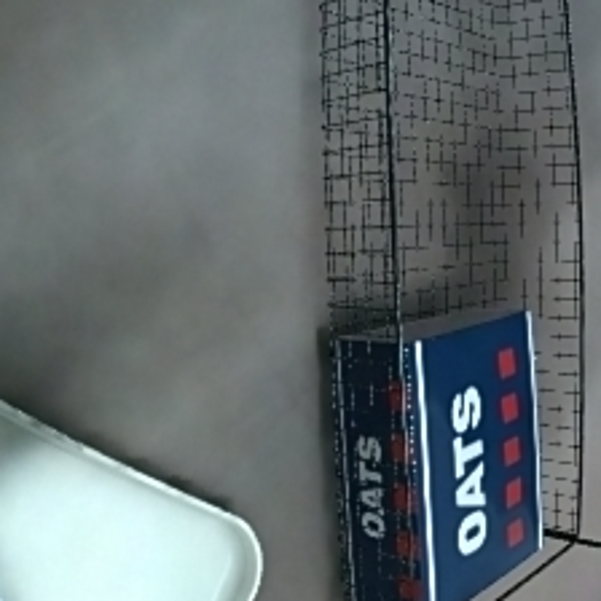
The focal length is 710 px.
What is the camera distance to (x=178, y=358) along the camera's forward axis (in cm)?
31.6

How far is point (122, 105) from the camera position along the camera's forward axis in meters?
0.289

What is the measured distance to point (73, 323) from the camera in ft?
0.924

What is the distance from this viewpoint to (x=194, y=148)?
1.032 feet

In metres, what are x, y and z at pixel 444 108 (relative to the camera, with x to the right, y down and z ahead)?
(0.090, -0.122, 0.431)

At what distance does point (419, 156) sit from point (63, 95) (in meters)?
0.225

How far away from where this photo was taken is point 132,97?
292mm

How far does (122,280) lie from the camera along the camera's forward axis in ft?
0.969

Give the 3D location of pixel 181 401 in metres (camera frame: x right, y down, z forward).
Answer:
(-0.054, 0.046, 0.318)

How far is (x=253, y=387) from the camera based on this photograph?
34.4 centimetres

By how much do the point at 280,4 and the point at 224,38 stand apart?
0.043 m

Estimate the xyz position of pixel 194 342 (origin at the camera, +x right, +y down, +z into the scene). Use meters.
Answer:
(-0.048, 0.019, 0.321)

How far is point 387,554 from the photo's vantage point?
13.82 inches

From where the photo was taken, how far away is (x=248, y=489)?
1.131 feet

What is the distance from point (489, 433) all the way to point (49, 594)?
23.8cm
